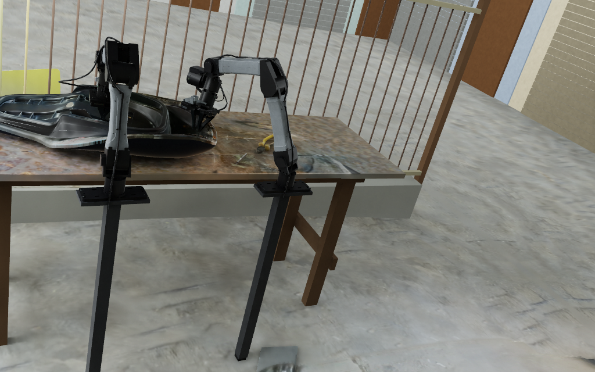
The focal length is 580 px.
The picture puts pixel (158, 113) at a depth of 223 centimeters.
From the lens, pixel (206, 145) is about 214 centimeters away.
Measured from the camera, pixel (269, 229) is 222 centimeters away.
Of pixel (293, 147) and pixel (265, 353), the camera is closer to pixel (293, 147).
